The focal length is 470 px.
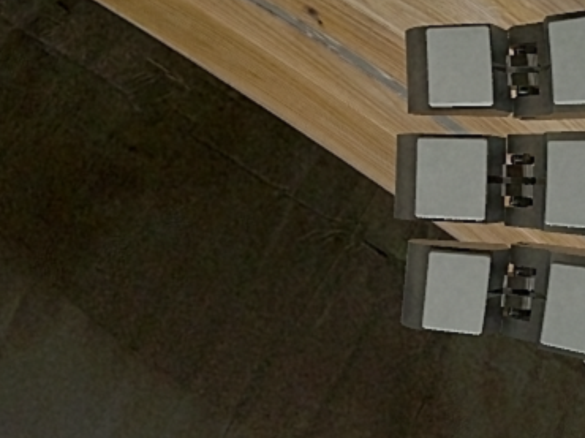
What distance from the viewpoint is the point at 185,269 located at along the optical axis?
68.4 centimetres

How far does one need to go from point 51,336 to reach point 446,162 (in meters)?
0.679

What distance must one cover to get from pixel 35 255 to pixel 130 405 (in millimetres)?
273

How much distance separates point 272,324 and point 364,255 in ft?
0.581

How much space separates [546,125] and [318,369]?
1.583 feet

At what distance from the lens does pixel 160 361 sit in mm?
655

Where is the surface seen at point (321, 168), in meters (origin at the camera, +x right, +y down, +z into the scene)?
(0.047, -0.081, 0.750)

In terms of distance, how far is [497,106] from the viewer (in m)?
0.136

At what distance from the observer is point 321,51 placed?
45.7cm

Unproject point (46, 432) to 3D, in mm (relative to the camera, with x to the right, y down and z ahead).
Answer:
(-382, 338, 614)

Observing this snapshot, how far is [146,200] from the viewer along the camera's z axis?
69.3 centimetres

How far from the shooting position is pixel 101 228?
2.218 feet

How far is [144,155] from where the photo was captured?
70.6 cm

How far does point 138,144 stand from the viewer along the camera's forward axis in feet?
2.325

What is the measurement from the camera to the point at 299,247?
71.7cm

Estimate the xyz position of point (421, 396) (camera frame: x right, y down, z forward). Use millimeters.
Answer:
(201, 280, 687)

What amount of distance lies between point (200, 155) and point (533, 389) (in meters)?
0.686

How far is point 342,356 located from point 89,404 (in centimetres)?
39.3
